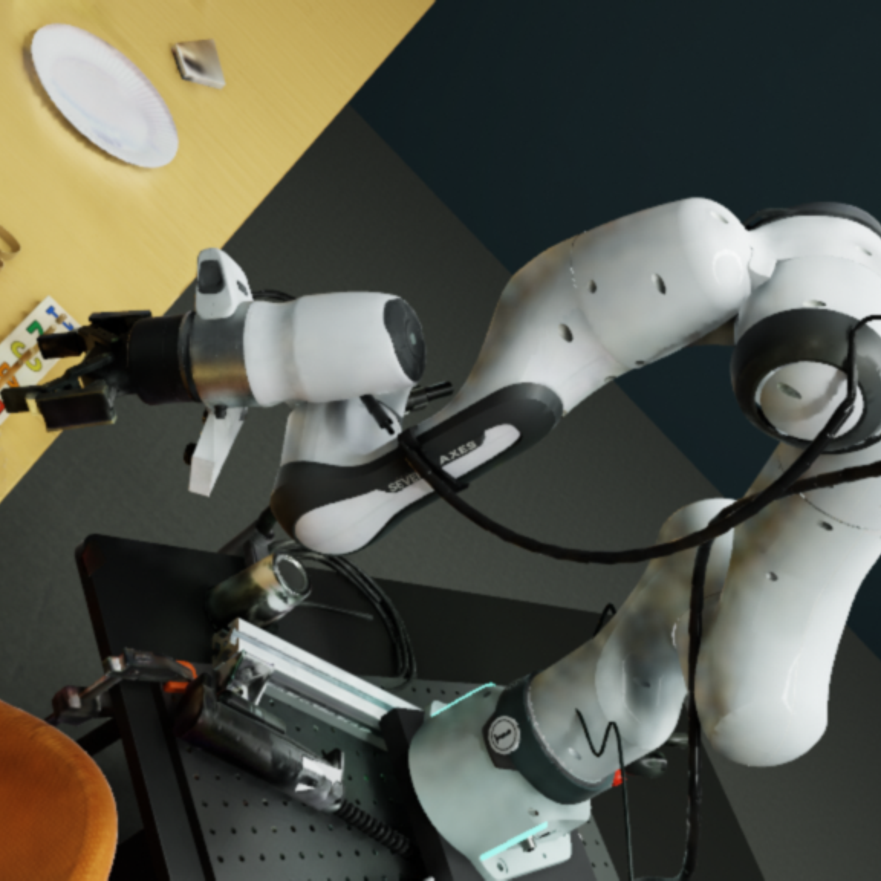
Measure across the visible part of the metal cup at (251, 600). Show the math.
Real span ≈ 10.9 cm
Opposite edges: (209, 624), (307, 570)
Apparent span = √((307 − 209)² + (624 − 570)²) = 112 px
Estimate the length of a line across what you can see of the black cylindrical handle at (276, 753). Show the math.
Real span ≈ 17.8 cm
Opposite edges: (180, 698), (345, 793)
Apparent span = √((345 − 180)² + (793 − 698)²) = 190 px
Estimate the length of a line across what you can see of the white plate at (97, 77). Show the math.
Real span ≈ 22.7 cm
Opposite edges: (38, 29), (169, 160)
Apparent span = √((169 − 38)² + (160 − 29)²) = 185 px
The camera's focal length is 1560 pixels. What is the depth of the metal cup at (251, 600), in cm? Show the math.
Distance from the camera = focal length × real span ÷ apparent span = 1560 × 10.9 ÷ 112 = 151.8 cm
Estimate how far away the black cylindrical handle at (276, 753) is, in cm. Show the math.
Distance from the camera = focal length × real span ÷ apparent span = 1560 × 17.8 ÷ 190 = 146.1 cm
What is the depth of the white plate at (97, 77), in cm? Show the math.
Distance from the camera = focal length × real span ÷ apparent span = 1560 × 22.7 ÷ 185 = 191.4 cm
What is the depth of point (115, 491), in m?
2.766
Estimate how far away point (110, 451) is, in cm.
282.1
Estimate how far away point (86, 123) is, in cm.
191.0
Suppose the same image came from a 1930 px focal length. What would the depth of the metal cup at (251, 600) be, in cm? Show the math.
Distance from the camera = focal length × real span ÷ apparent span = 1930 × 10.9 ÷ 112 = 187.8 cm
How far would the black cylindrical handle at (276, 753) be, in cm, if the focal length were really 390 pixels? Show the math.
Distance from the camera = focal length × real span ÷ apparent span = 390 × 17.8 ÷ 190 = 36.5 cm
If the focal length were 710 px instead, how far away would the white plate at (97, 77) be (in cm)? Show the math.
Distance from the camera = focal length × real span ÷ apparent span = 710 × 22.7 ÷ 185 = 87.1 cm
